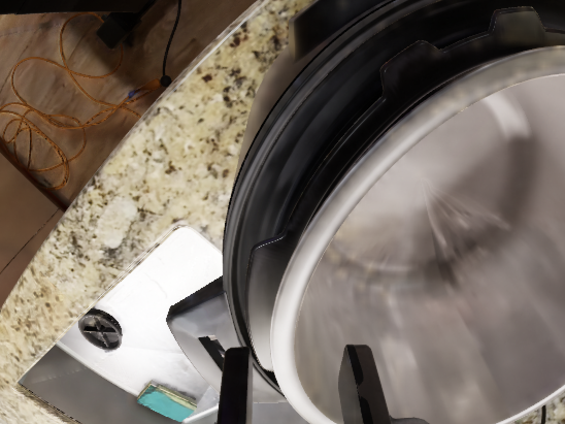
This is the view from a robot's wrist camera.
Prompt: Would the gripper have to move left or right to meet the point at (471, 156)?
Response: right

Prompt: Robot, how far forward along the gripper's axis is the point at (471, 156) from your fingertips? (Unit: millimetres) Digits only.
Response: 140

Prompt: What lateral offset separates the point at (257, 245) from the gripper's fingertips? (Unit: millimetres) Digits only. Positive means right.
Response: -12

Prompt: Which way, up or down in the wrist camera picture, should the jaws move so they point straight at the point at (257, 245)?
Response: up

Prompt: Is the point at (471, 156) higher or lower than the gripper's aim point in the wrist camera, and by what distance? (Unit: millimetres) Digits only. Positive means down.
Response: -19

